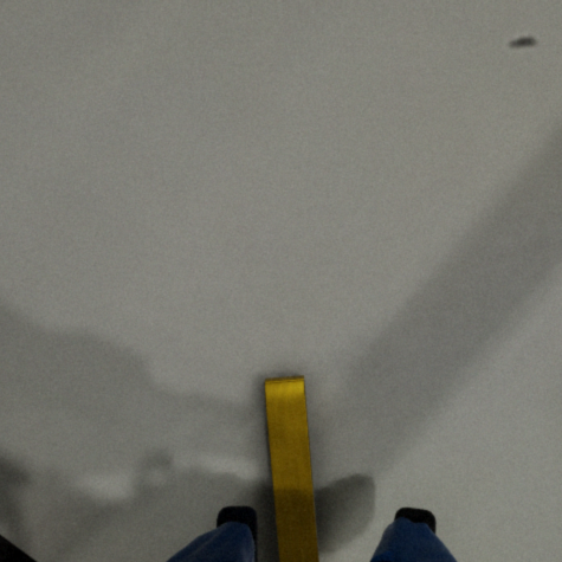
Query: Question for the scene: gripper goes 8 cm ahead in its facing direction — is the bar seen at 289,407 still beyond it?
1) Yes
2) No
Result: 2) No
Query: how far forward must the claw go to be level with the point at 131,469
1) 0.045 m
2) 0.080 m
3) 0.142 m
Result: 1) 0.045 m
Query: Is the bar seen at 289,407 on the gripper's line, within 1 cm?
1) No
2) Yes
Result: 1) No
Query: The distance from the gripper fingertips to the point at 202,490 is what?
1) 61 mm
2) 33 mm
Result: 1) 61 mm
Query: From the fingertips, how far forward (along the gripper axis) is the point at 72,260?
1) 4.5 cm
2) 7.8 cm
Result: 1) 4.5 cm
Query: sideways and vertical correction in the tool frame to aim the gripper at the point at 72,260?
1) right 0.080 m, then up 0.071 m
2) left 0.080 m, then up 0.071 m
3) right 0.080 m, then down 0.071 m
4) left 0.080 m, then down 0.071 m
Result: 2) left 0.080 m, then up 0.071 m
